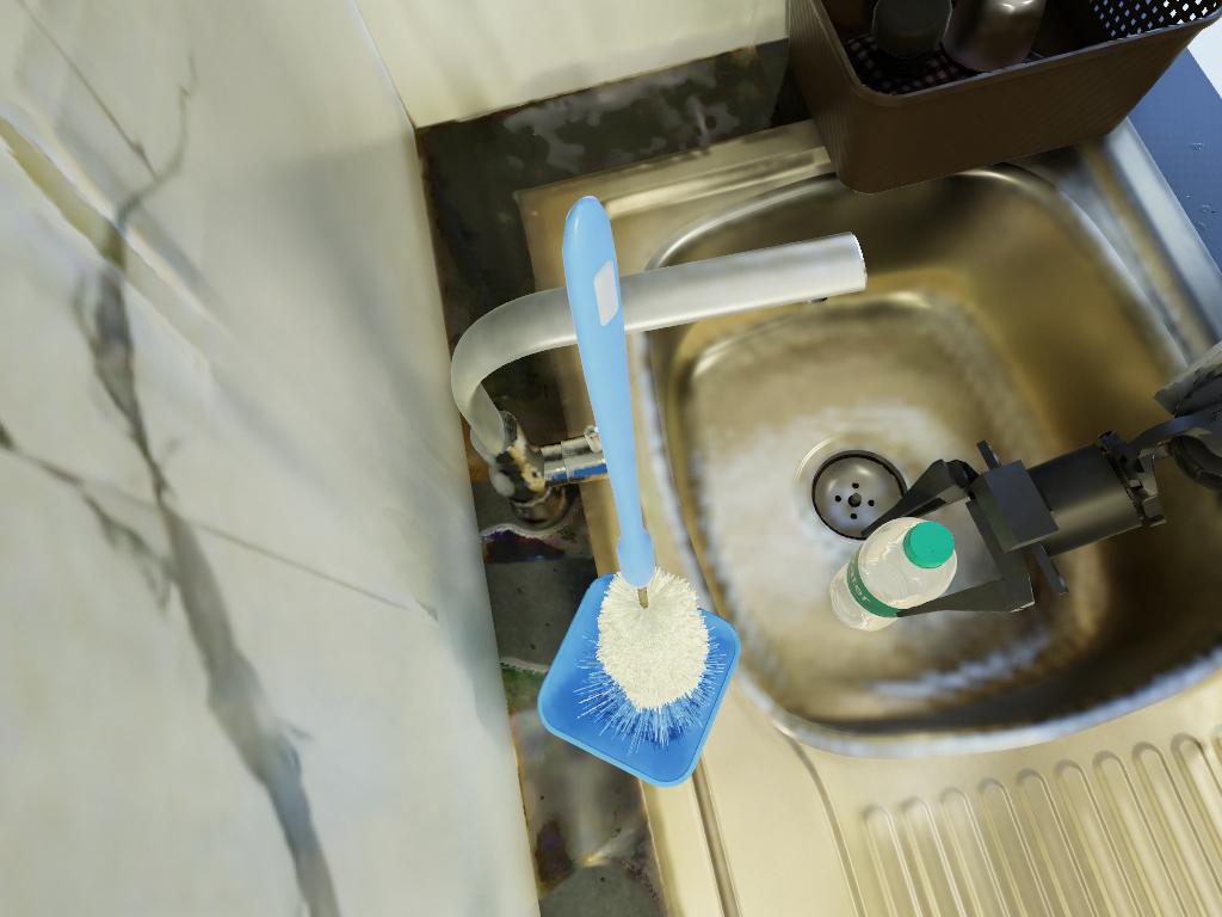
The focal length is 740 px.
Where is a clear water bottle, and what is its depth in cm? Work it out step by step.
Position in the image: (886, 574)
Opposite edges: (861, 545), (916, 605)
Apparent size = √((916 − 861)² + (605 − 545)²) = 81 px
Real size ≈ 5.3 cm
Depth = focal length × real size / apparent size = 740 × 5.3 / 81 = 48.4 cm
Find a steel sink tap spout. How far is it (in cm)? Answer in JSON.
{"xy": [664, 293], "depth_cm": 28.6}
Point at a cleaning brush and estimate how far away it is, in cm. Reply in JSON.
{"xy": [662, 626], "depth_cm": 26.8}
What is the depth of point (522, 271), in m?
0.574
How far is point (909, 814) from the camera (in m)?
0.435
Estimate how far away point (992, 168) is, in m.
0.575
